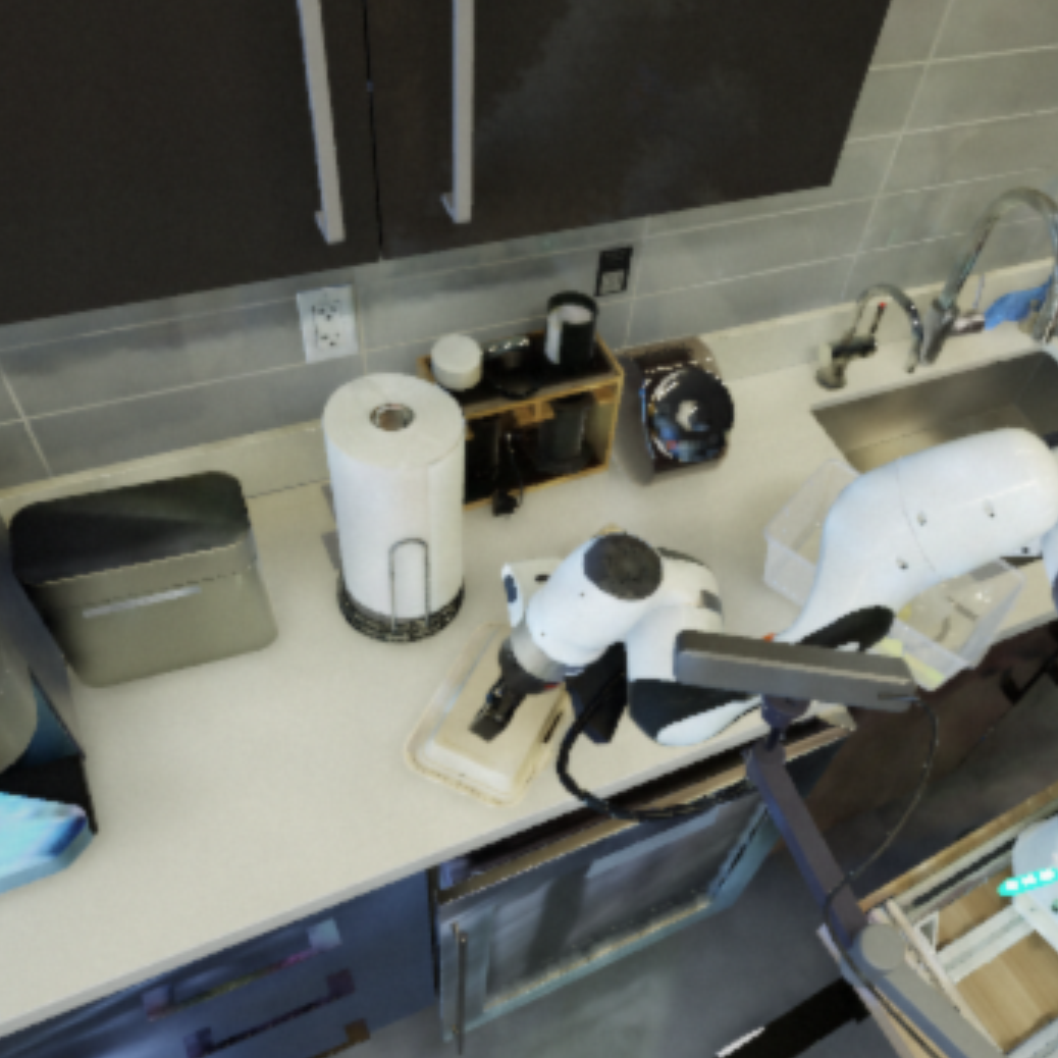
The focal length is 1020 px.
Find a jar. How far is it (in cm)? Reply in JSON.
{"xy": [628, 451], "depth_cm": 148.4}
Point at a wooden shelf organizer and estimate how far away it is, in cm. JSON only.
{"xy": [594, 377], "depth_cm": 139.3}
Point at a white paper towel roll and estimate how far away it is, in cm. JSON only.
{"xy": [374, 472], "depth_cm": 108.3}
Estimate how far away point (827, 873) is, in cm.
75.3
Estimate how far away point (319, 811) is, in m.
1.185
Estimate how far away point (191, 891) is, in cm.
111.3
